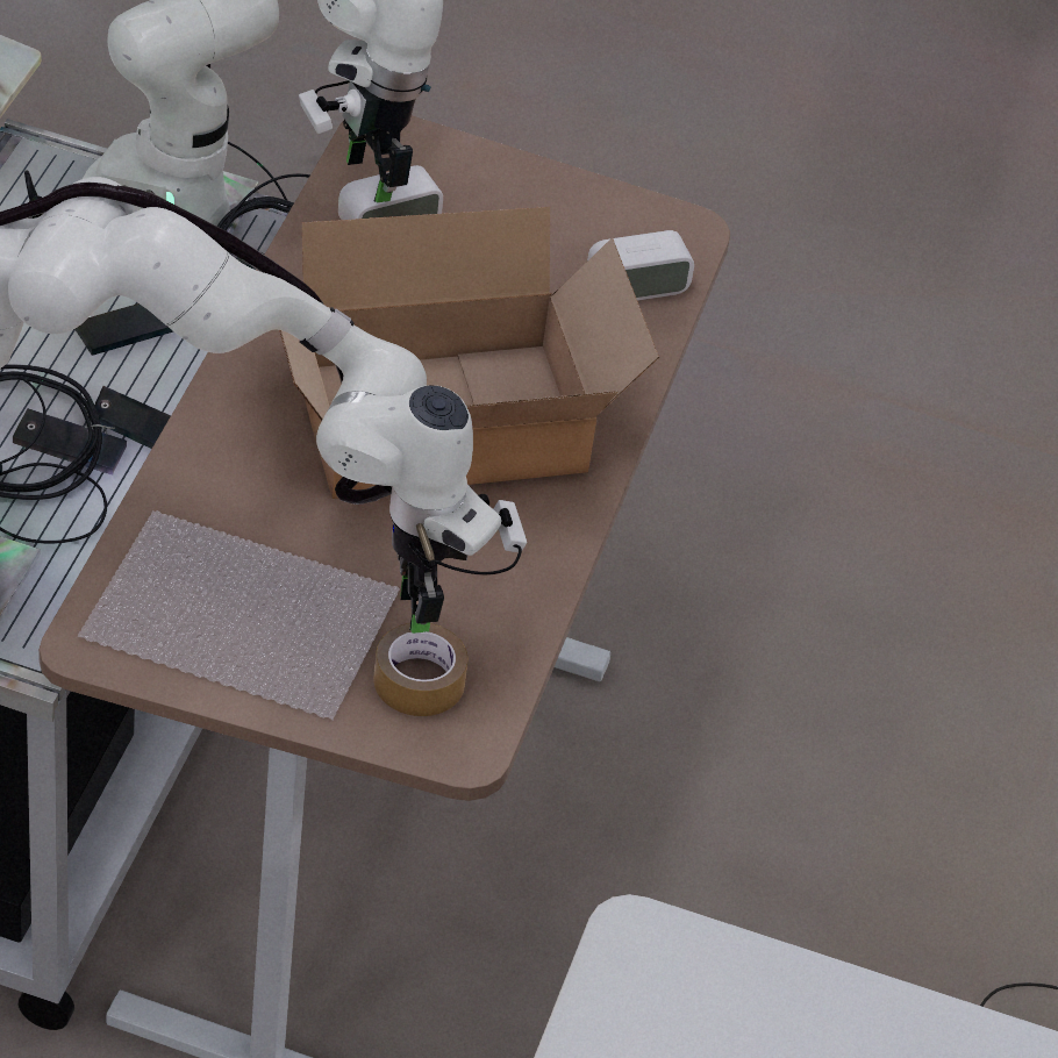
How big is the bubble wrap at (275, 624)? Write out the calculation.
True size ≈ 33.9 cm
Endpoints: (115, 572), (365, 654)
Size in pixels = √((365 − 115)² + (654 − 572)²) = 263 px
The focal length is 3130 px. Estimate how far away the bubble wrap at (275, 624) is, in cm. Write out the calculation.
Depth = focal length × true size ÷ size in pixels = 3130 × 33.9 ÷ 263 = 403.4 cm
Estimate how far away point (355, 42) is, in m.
4.289
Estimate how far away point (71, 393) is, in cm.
435.5
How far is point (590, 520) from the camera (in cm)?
407.5
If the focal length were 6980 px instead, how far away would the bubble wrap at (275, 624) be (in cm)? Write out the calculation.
Depth = focal length × true size ÷ size in pixels = 6980 × 33.9 ÷ 263 = 899.7 cm
